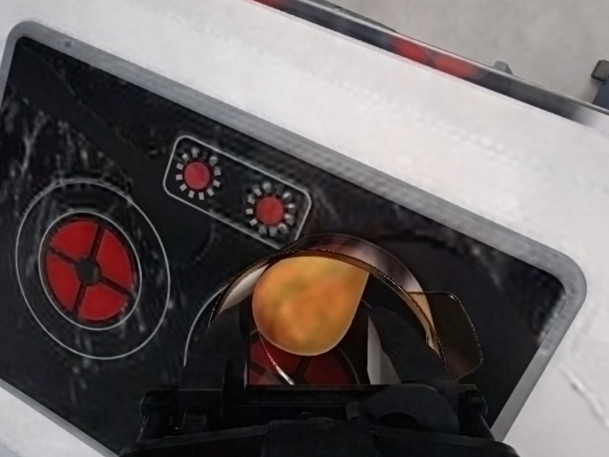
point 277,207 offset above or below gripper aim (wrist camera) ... Up by 0.045 m
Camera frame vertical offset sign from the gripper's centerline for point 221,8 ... Up
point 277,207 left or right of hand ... Left
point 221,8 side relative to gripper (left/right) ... Left
